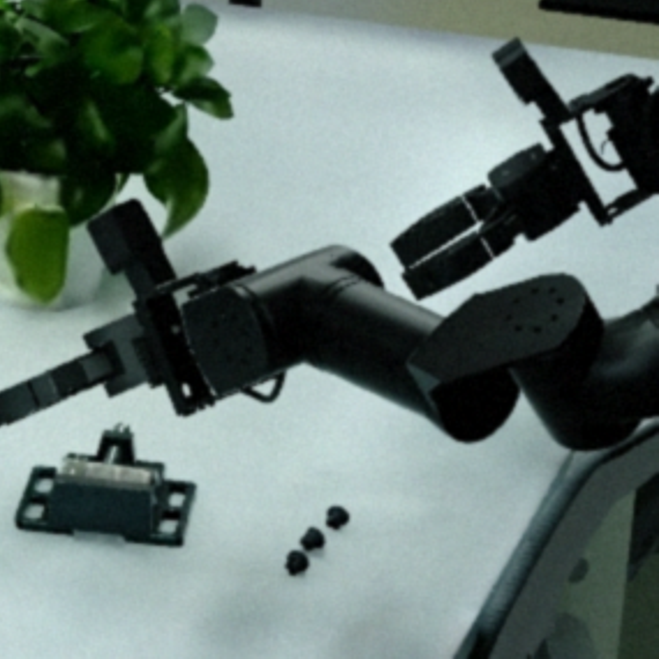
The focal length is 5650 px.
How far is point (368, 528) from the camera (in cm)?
457.3
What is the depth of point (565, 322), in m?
4.04
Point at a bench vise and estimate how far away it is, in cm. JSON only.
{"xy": [142, 500], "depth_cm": 448.7}
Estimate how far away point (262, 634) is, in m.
4.30
